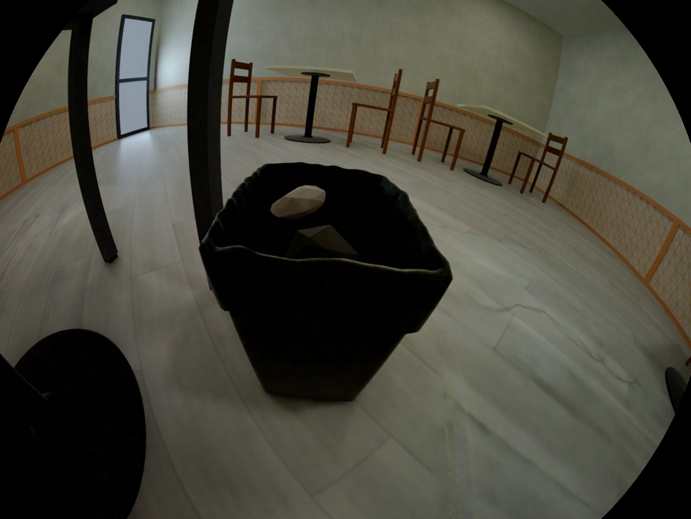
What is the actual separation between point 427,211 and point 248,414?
1139 millimetres

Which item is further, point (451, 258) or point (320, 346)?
point (451, 258)

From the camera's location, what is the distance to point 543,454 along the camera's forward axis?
289mm

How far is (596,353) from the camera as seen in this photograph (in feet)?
1.691

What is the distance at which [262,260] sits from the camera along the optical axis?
178 millimetres

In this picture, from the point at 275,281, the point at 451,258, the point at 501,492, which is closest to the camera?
the point at 275,281

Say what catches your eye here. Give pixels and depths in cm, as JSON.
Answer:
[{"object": "waste bin", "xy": [339, 308], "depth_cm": 21.1}]

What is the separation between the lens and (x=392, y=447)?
0.331 metres

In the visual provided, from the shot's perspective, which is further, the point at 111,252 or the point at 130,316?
the point at 111,252

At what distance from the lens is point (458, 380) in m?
0.452

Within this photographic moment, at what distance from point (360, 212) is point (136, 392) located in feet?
1.783

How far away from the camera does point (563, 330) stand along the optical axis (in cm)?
60.1

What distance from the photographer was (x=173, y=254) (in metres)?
0.637

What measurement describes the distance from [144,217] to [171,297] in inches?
21.15

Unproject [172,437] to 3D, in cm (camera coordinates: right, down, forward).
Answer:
(-28.4, 29.2, 26.9)

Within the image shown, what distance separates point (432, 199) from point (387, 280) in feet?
4.330

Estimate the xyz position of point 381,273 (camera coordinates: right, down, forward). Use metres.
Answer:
(0.027, 0.010, 0.189)

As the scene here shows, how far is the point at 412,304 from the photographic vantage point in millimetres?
202
